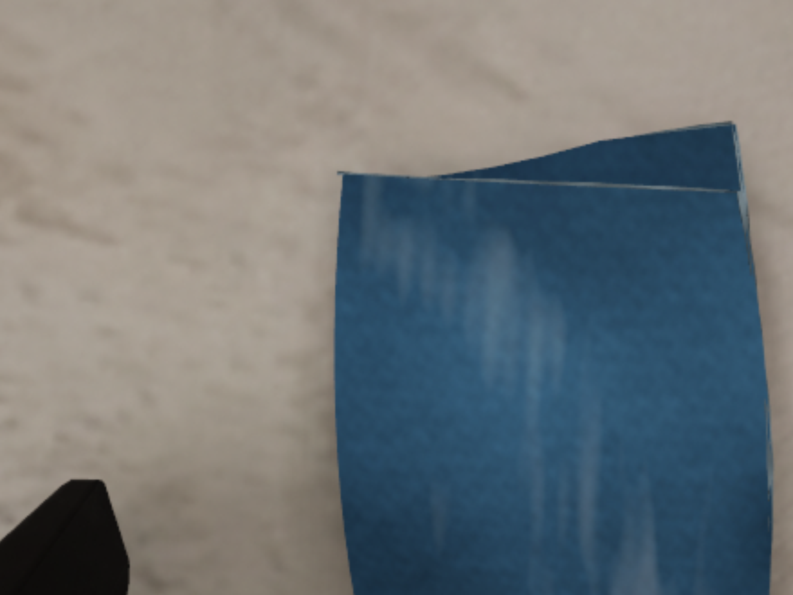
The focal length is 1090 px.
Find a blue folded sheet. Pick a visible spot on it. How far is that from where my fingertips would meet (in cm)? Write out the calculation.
Where the fingertips would meet: pixel (518, 520), depth: about 10.3 cm
Blue folded sheet: pixel (543, 514), depth: about 13.7 cm
Ahead = object depth - fingertip depth = 13.7 - 10.3 = 3.4 cm
Right of the fingertips: about 0.4 cm
Down from the fingertips: about 1.0 cm
Total distance = sqrt(ahead^2 + right^2 + down^2) = sqrt(3.4^2 + 0.4^2 + 1.0^2) = 3.6 cm
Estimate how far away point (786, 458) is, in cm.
14.9
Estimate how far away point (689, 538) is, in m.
0.136
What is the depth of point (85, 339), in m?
0.144
